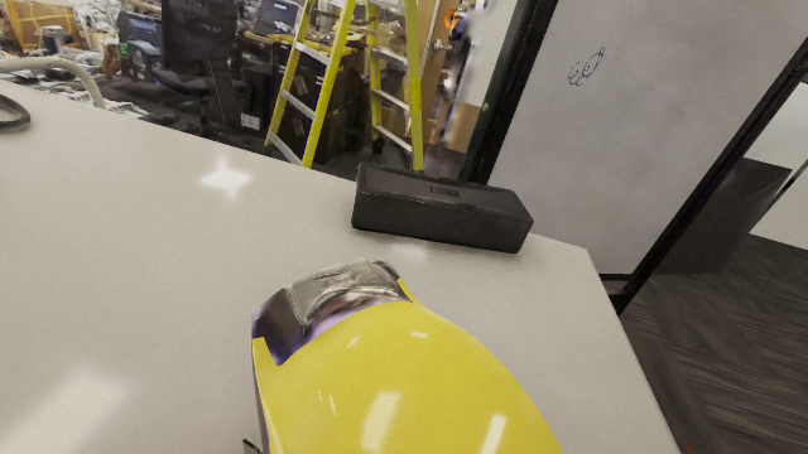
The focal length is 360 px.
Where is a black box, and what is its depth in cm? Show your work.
Location: (412, 196)
Edge pixels: (353, 194), (532, 224)
Size in the image = sqrt((532 - 353)^2 + (224 - 194)^2) = 181 px
Physical size ≈ 12.2 cm
Depth = focal length * physical size / size in the image = 360 * 12.2 / 181 = 24.3 cm
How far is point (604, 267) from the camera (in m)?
0.96
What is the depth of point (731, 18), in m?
0.63
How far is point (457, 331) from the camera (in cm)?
7.8
